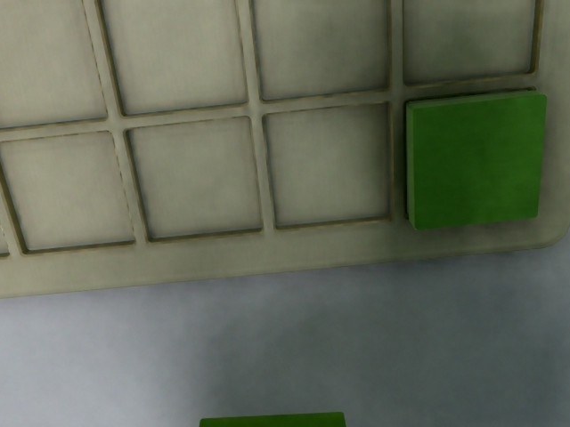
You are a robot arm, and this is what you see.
The estimated depth of the surface at 372,400 from the camera is 0.141 m.
The scene depth at the green square tile @ 468,149 is 0.099 m.
The distance between the camera and the surface at 458,127 comes out to 0.098 m.
In camera coordinates, the surface at 154,345 has a depth of 0.133 m.
